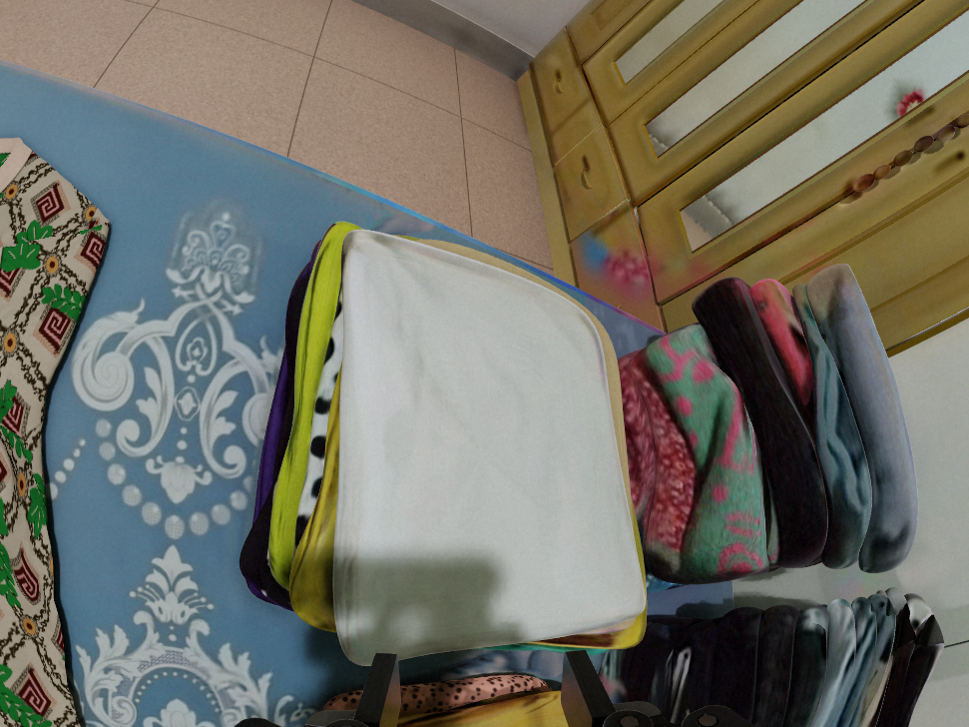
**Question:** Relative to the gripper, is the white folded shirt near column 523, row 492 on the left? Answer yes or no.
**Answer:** no

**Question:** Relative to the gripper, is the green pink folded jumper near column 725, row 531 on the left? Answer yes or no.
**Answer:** no

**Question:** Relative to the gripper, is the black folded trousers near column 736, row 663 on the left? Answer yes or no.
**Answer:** no

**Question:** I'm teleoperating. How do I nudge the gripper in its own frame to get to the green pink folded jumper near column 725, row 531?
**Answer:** right 25.9 cm, down 6.5 cm, forward 30.3 cm

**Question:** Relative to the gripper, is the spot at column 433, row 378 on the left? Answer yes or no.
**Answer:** yes

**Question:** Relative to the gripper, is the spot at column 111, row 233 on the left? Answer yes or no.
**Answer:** yes

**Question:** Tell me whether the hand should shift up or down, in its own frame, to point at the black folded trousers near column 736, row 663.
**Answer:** down

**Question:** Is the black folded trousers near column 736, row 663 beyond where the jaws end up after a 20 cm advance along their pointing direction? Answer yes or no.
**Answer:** yes

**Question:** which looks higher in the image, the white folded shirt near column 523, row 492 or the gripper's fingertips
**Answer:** the white folded shirt near column 523, row 492

